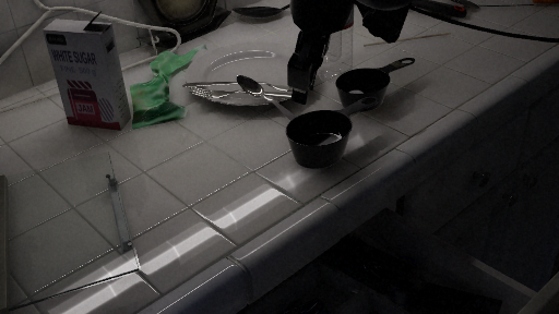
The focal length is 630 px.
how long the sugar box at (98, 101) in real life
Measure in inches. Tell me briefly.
around 6.8 inches
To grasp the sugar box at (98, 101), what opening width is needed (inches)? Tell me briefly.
Roughly 4.0 inches.
